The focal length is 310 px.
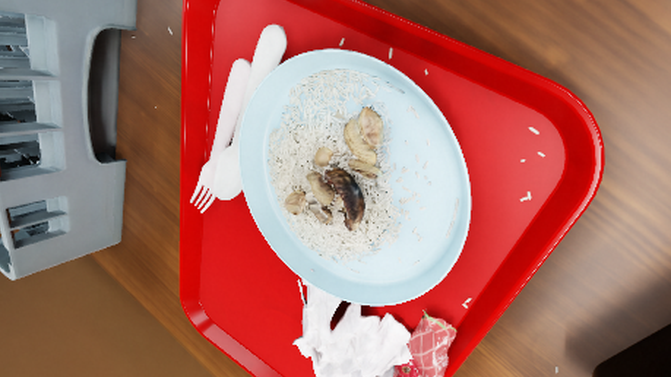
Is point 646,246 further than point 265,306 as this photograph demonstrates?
No

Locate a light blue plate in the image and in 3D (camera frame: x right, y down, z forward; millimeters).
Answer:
[448, 187], at (75, 0, 194)

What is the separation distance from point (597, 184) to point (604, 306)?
9.0cm

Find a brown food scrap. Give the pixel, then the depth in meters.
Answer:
(344, 180), 0.211 meters

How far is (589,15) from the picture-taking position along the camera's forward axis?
0.136m

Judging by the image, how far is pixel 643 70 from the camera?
129 millimetres

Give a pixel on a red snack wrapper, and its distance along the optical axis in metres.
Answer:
(429, 344), 0.233 metres

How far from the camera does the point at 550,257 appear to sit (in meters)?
0.177

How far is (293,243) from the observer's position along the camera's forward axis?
0.938 ft

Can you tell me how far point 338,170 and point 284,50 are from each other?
0.092 meters

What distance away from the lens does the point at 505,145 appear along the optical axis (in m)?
0.170

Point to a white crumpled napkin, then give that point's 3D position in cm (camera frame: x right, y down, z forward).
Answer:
[379, 345], at (3.9, 13.2, 25.3)

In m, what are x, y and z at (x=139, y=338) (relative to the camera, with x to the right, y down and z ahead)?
(-0.278, 0.223, 0.509)

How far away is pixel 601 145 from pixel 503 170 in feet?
0.168

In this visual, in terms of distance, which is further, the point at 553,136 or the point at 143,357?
the point at 143,357

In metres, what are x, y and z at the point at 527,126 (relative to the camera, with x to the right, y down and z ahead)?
(0.109, -0.035, 0.161)

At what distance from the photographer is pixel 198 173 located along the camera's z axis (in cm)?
33.1

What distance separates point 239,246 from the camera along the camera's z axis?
1.130 ft

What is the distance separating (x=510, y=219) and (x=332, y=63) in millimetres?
152

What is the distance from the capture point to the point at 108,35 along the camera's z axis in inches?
13.12

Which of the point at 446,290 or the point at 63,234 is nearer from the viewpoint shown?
the point at 446,290
